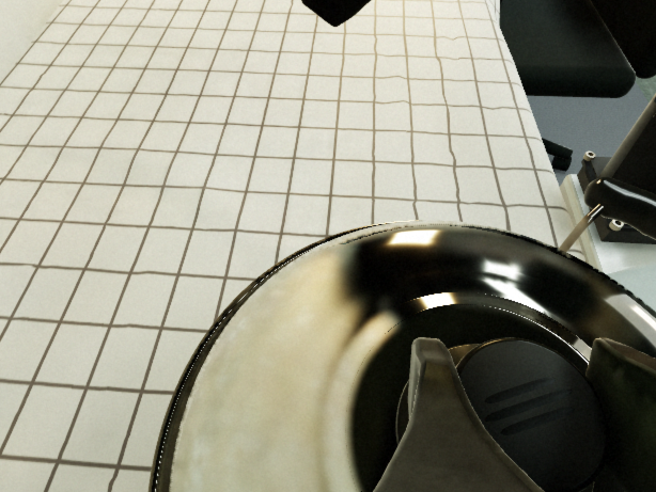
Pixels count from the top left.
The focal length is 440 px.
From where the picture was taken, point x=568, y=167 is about 145.1 cm away.
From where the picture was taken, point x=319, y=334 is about 15.2 cm away.
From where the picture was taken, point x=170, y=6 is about 61.9 cm away.
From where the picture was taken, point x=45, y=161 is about 43.7 cm away.
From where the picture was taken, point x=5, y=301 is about 34.5 cm away.
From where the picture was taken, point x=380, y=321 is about 15.1 cm away.
